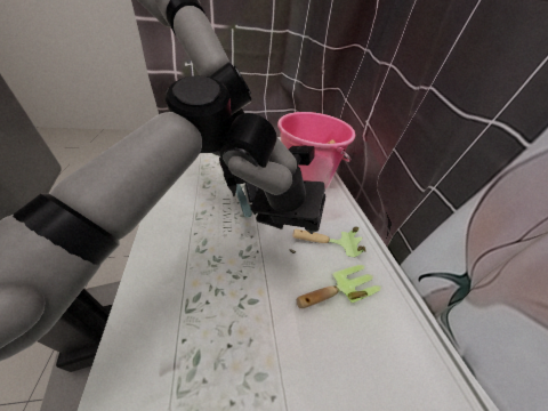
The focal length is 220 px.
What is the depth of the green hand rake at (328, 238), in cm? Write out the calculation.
Physical span ≈ 15.2 cm
Edges: (293, 231), (357, 244)
Span in the image = √((357 - 293)² + (244 - 231)²) = 65 px
Depth = focal length · physical span / span in the image = 220 · 15.2 / 65 = 51.4 cm
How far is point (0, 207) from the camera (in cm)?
29.0
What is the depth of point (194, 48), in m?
0.339
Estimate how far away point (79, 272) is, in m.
0.151
